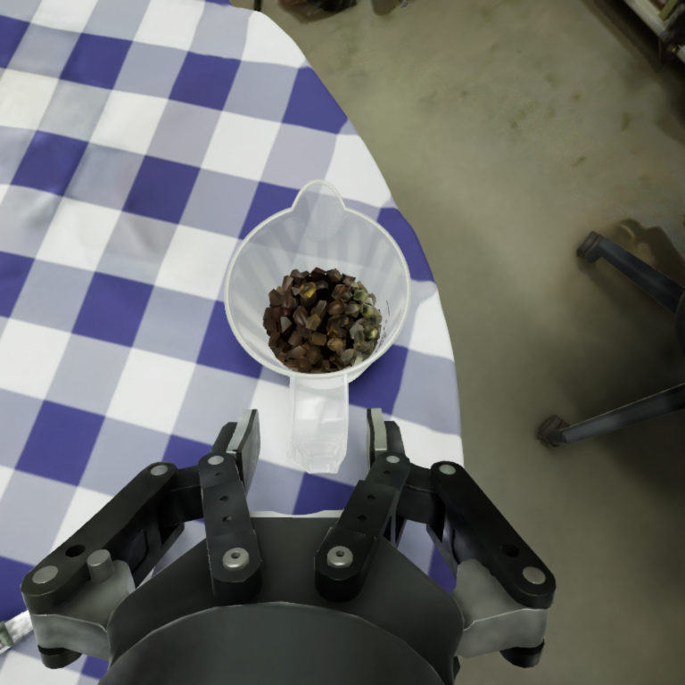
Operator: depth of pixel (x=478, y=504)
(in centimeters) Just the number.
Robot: 15.0
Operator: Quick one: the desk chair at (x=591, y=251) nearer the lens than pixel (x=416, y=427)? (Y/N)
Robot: N
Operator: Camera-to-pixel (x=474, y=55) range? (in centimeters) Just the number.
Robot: 122.3
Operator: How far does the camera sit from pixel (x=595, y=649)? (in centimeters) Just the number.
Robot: 90.7
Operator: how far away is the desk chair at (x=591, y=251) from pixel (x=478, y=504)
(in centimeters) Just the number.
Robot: 100.1
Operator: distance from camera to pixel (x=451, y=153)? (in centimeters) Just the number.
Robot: 115.9
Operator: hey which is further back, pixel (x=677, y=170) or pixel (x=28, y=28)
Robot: pixel (x=677, y=170)
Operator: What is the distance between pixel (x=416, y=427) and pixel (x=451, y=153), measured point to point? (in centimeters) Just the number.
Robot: 102.9
